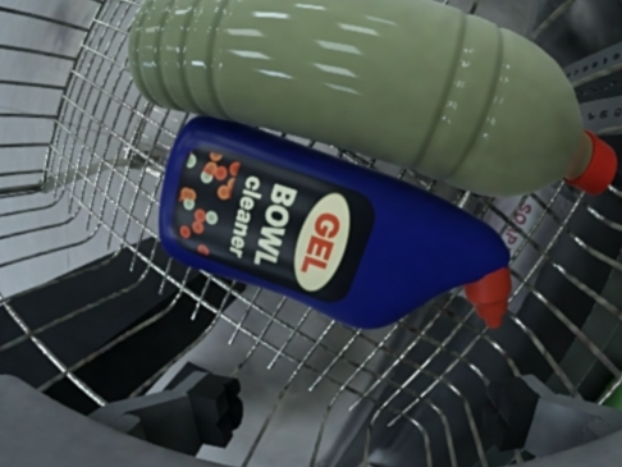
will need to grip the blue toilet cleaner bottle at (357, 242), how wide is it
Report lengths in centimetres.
8 centimetres
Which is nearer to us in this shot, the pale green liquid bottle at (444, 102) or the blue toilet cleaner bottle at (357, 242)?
The pale green liquid bottle
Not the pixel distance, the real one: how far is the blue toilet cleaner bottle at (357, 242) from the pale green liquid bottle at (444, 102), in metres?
0.07 metres
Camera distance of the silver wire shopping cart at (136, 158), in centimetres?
55 centimetres
